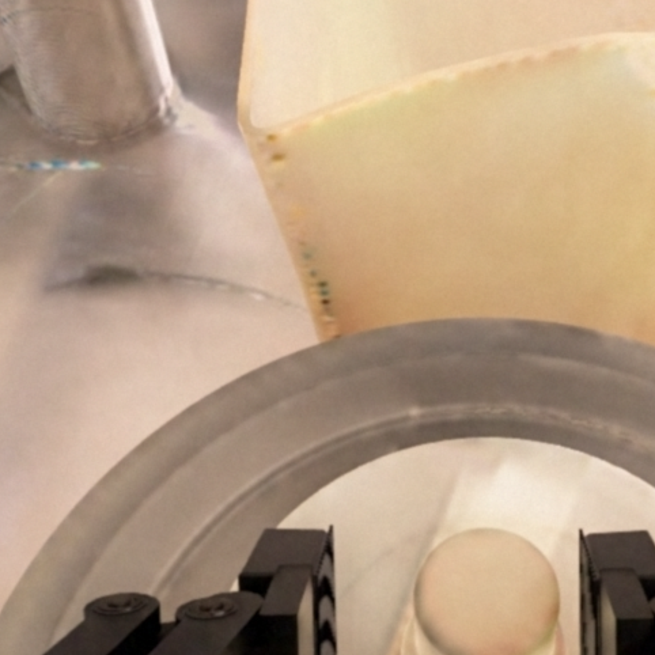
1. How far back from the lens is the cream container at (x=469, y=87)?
25.0 cm.
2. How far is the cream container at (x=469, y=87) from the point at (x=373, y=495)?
9.4 cm.
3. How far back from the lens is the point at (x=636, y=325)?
34.1 cm.
